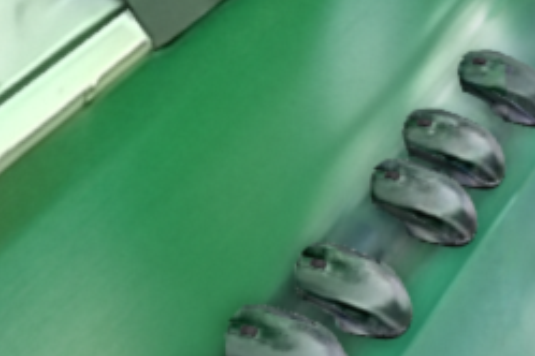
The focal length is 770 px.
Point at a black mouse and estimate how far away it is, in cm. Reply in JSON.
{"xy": [426, 129], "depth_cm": 80.7}
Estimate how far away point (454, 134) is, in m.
0.800
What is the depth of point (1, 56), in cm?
79.0
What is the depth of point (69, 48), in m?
0.809
